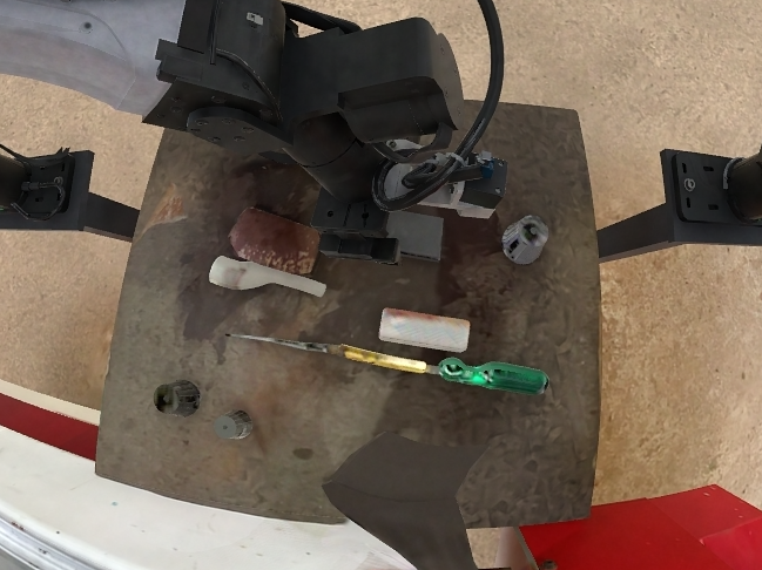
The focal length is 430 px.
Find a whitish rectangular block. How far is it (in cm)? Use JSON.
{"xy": [417, 332], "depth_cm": 44.2}
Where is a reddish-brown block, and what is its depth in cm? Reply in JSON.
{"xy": [291, 245], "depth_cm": 49.6}
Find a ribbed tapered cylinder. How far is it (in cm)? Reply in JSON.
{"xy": [177, 395], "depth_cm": 42.4}
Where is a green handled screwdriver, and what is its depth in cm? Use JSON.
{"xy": [452, 366], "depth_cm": 42.6}
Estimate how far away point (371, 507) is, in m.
0.242
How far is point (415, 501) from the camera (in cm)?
23.9
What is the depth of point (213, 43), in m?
0.173
